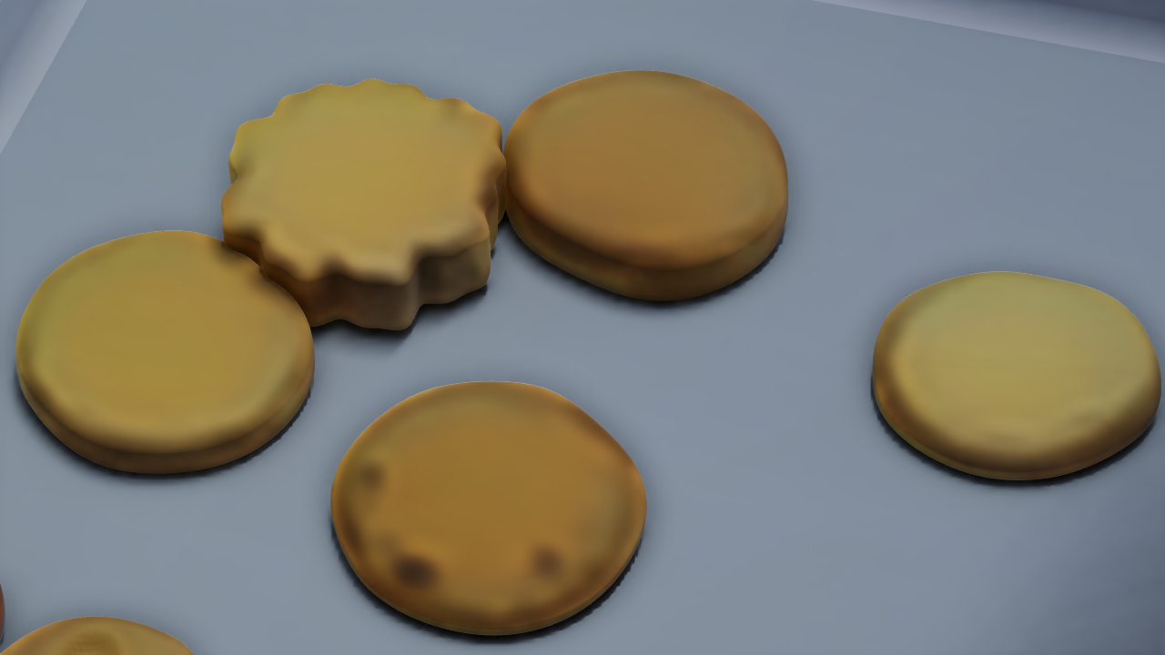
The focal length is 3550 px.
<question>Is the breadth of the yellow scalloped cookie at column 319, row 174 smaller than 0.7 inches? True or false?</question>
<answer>False</answer>
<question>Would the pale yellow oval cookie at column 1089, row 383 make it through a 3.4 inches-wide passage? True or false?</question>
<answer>True</answer>
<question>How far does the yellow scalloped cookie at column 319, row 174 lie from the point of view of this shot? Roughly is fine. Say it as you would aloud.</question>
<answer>Twenty-one inches</answer>
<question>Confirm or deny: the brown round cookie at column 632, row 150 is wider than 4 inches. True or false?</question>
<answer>False</answer>
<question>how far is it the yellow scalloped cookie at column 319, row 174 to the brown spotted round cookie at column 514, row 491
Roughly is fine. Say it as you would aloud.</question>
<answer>Three inches</answer>
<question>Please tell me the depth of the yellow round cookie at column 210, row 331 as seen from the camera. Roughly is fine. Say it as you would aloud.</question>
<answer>Twenty-one inches</answer>
